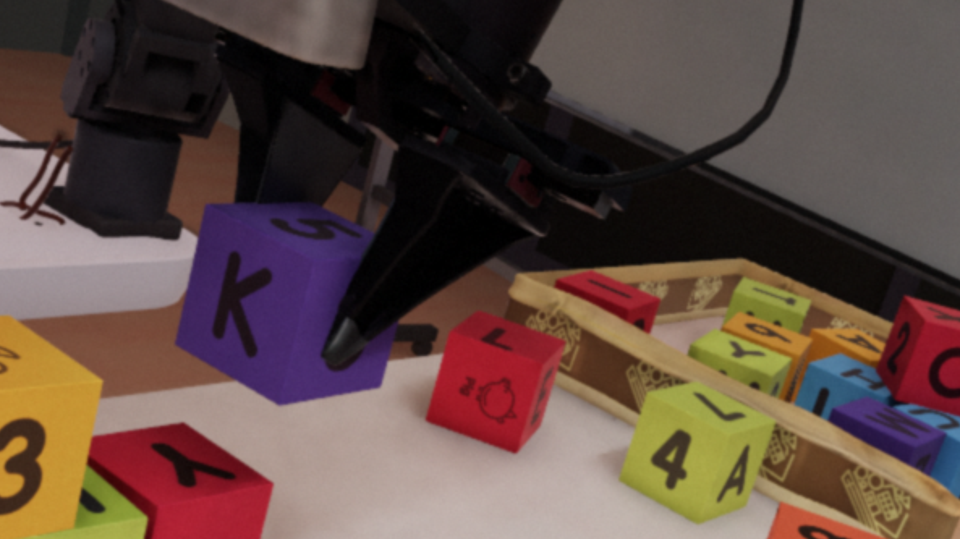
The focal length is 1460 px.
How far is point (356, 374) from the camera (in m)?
0.493
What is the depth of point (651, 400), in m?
0.727
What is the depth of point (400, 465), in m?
0.684
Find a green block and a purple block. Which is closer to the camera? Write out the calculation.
Green block: pixel (682, 449), depth ≈ 72.0 cm
Purple block: pixel (256, 269), depth ≈ 46.4 cm
Depths: 46.4 < 72.0
Answer: purple block
